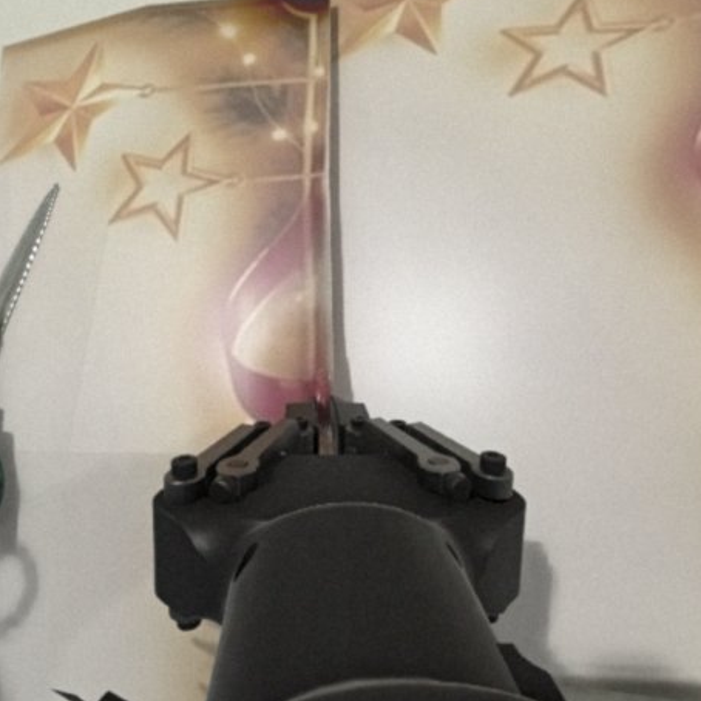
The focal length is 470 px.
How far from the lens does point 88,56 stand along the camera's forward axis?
1.065 ft

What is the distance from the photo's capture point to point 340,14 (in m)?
0.329

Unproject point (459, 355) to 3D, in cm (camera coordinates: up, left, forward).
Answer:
(-0.1, -5.6, 25.4)

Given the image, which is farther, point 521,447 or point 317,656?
point 521,447

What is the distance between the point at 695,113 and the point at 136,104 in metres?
0.336

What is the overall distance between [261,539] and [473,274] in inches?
8.05

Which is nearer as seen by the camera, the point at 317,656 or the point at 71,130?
the point at 317,656

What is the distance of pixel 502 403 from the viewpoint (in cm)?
24.4

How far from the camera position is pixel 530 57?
280mm

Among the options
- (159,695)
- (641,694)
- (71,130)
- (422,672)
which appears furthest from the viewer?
(71,130)

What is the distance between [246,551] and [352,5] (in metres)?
0.379

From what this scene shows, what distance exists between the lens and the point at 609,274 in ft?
0.798

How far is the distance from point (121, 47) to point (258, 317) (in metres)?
0.247

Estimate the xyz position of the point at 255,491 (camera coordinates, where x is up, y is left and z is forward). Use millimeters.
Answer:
(-35, 25, 121)

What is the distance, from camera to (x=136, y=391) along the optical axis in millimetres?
253

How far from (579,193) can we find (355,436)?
19.0 centimetres

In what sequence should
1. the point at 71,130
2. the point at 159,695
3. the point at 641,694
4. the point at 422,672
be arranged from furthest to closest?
the point at 71,130 → the point at 159,695 → the point at 641,694 → the point at 422,672

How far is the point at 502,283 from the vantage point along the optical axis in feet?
0.840

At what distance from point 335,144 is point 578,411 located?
0.217 meters

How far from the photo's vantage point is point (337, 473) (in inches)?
5.23

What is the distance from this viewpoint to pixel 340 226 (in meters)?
0.290

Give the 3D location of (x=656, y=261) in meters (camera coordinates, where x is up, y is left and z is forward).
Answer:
(0.045, -0.149, 0.239)

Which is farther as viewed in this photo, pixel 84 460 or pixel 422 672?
pixel 84 460
